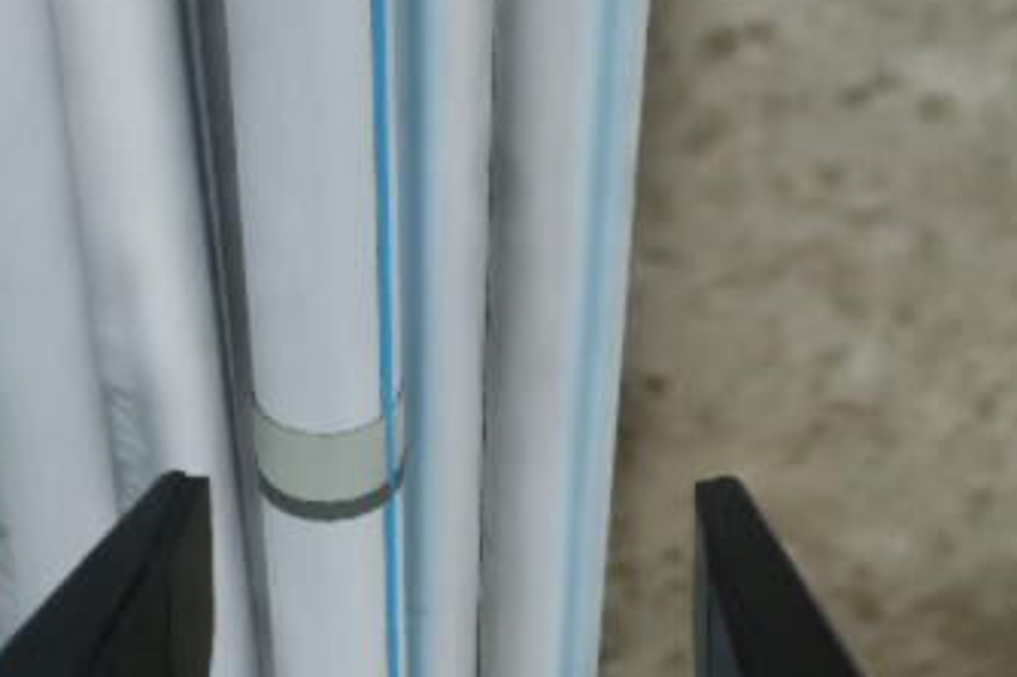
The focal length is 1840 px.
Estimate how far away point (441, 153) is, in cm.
20.0
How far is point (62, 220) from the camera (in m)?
0.189
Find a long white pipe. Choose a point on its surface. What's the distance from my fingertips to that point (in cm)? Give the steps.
Where the fingertips would meet: at (459, 662), depth ≈ 12.2 cm
Long white pipe: at (320, 399), depth ≈ 20.0 cm
Ahead = object depth - fingertip depth = 20.0 - 12.2 = 7.8 cm
Right of the fingertips ≈ -1.9 cm
Down from the fingertips ≈ -0.9 cm
Distance = √(ahead² + right² + down²) = √(7.8² + (-1.9)² + (-0.9)²) = 8.1 cm
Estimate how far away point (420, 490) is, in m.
0.227
